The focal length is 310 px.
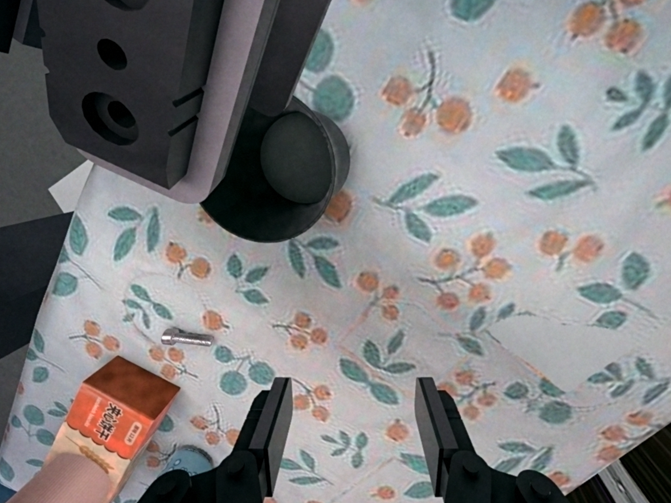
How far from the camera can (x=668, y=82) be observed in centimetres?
20.0

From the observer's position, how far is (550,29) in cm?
20.2

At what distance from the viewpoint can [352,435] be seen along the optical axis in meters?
0.367

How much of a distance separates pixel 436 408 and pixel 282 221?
14.7cm

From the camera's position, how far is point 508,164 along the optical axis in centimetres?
23.8

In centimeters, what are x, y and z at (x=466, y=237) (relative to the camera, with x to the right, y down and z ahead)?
(11.7, -1.3, 26.5)

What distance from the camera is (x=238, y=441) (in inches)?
4.64

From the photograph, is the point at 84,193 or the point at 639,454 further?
the point at 639,454

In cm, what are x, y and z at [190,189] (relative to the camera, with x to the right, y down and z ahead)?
(-2.4, -1.1, 5.2)

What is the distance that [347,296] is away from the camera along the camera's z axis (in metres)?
0.306

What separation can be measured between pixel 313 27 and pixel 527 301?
29.0 cm

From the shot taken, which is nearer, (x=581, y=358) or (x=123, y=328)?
(x=581, y=358)

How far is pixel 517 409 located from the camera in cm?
31.6

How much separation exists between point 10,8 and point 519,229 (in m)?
0.470

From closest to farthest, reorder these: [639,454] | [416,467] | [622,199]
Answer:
[622,199] < [416,467] < [639,454]

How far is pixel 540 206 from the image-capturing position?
0.245 metres

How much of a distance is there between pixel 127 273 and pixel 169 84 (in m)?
0.371
